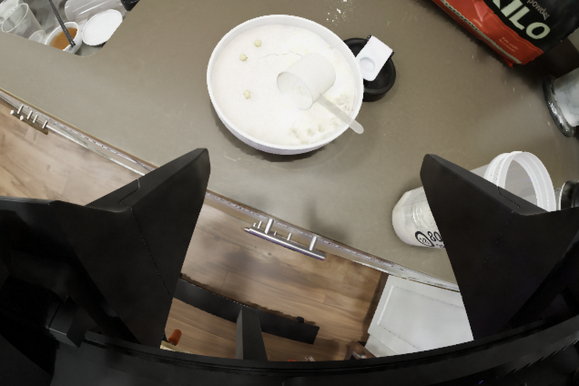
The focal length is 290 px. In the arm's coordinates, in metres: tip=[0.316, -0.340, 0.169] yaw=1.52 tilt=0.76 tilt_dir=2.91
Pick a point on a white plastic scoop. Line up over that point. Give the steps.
White plastic scoop: pixel (320, 79)
Going straight down, the gripper lands at: (267, 206)
Offset right in the picture ~ 0.039 m
Offset up in the picture ~ 0.118 m
Picture right, in the arm's axes = (cos(yaw), sin(yaw)) = (cos(1.52), sin(1.52)) = (0.051, 0.999)
Picture up, in the arm's axes = (-sin(yaw), cos(yaw)) = (-0.999, 0.051)
Move = offset right * picture right + offset up * picture up = 0.039 * (0.051, 0.999) + 0.118 * (-0.999, 0.051) = (-0.116, 0.045) m
New position = tip + move = (0.316, -0.340) + (-0.116, 0.045) = (0.200, -0.295) m
Distance to move = sqrt((-0.116)**2 + 0.045**2) = 0.124 m
Lined up before moving (within 0.02 m)? 0.124 >= 0.02, so no
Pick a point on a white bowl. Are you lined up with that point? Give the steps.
White bowl: pixel (327, 37)
Going straight down, the gripper lands at: (267, 206)
Offset right in the picture ~ 0.055 m
Offset up in the picture ~ 0.193 m
Picture right, in the arm's axes = (cos(yaw), sin(yaw)) = (cos(1.52), sin(1.52)) = (0.051, 0.999)
Picture up, in the arm's axes = (-sin(yaw), cos(yaw)) = (-0.999, 0.051)
Move = offset right * picture right + offset up * picture up = 0.055 * (0.051, 0.999) + 0.193 * (-0.999, 0.051) = (-0.190, 0.065) m
New position = tip + move = (0.316, -0.340) + (-0.190, 0.065) = (0.126, -0.275) m
Distance to move = sqrt((-0.190)**2 + 0.065**2) = 0.201 m
Lined up (within 0.02 m)? 0.201 >= 0.02, so no
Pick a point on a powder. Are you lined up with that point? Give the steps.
Powder: pixel (283, 35)
Going straight down, the gripper lands at: (267, 206)
Offset right in the picture ~ 0.003 m
Offset up in the picture ~ 0.191 m
Picture right, in the arm's axes = (cos(yaw), sin(yaw)) = (cos(1.52), sin(1.52)) = (0.051, 0.999)
Picture up, in the arm's axes = (-sin(yaw), cos(yaw)) = (-0.999, 0.051)
Move = offset right * picture right + offset up * picture up = 0.003 * (0.051, 0.999) + 0.191 * (-0.999, 0.051) = (-0.191, 0.013) m
New position = tip + move = (0.316, -0.340) + (-0.191, 0.013) = (0.125, -0.327) m
Distance to move = sqrt((-0.191)**2 + 0.013**2) = 0.191 m
Lined up (within 0.02 m)? 0.191 >= 0.02, so no
